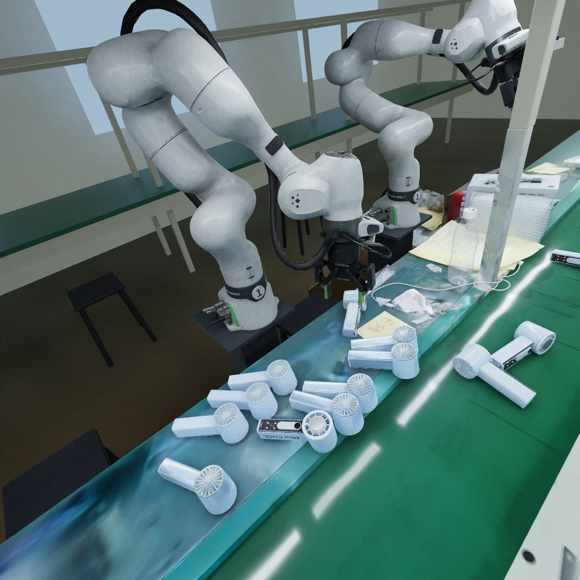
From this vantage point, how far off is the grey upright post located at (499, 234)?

87.1 centimetres

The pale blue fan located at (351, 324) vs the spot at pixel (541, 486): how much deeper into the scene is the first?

31.6 centimetres

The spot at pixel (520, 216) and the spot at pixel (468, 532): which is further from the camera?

the spot at pixel (520, 216)

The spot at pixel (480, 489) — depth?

57.1 centimetres

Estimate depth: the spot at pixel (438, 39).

106.1 centimetres

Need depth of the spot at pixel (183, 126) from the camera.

73.3 centimetres

